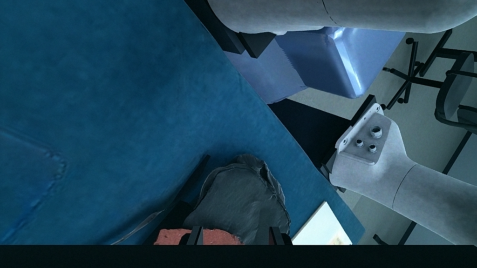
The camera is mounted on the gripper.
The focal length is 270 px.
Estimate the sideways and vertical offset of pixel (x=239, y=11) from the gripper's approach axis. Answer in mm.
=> 3 millimeters to the right, then 199 millimeters up
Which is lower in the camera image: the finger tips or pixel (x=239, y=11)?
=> the finger tips
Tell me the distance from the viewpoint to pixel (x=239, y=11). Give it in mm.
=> ~289 millimeters
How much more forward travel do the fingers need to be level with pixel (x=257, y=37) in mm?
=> ~178 millimeters
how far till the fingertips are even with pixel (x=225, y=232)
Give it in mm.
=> ~176 millimeters
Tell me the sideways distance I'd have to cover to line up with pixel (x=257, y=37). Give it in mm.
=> 27 millimeters to the right
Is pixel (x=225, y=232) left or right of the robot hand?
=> left
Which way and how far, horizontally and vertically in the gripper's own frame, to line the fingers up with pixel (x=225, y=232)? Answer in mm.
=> 17 millimeters to the left, then 84 millimeters down
